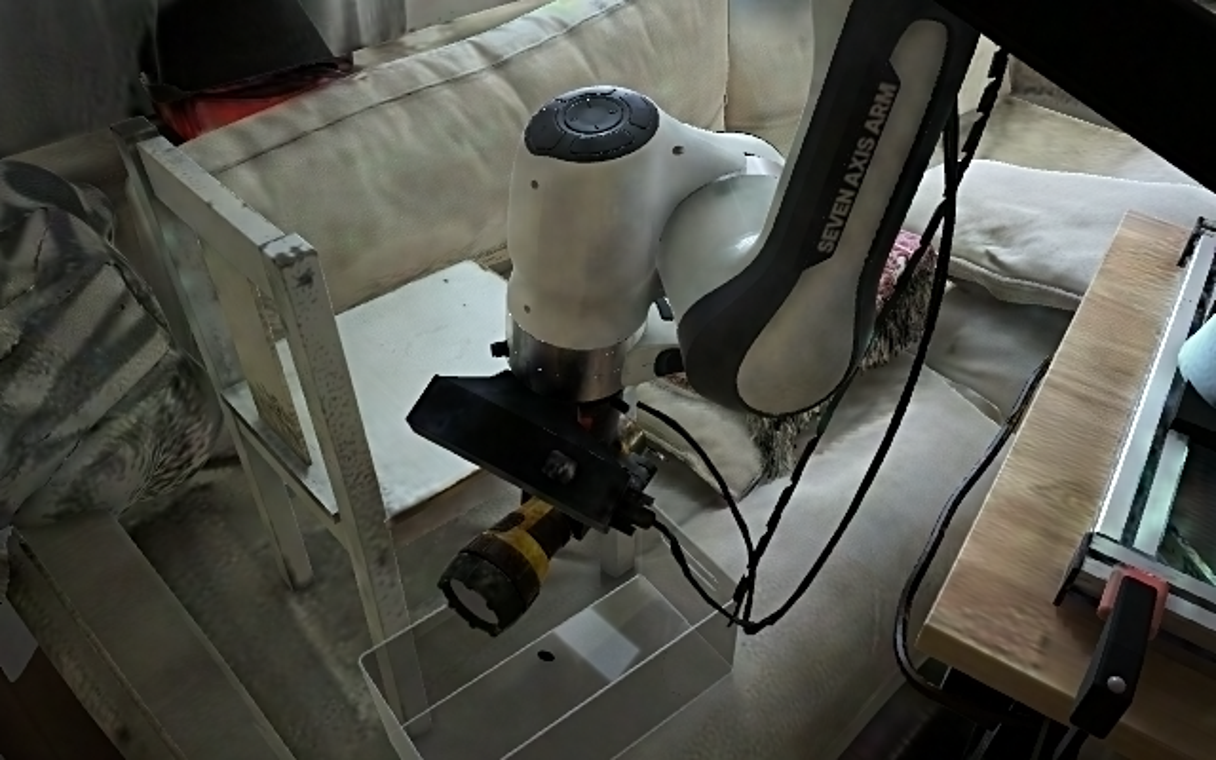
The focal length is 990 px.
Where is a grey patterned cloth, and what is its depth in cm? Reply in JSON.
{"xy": [38, 384], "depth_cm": 82.1}
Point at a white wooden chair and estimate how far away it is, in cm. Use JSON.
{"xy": [360, 386], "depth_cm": 88.7}
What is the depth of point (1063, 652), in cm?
60.5
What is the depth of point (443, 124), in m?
1.153
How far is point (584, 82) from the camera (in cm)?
127.7
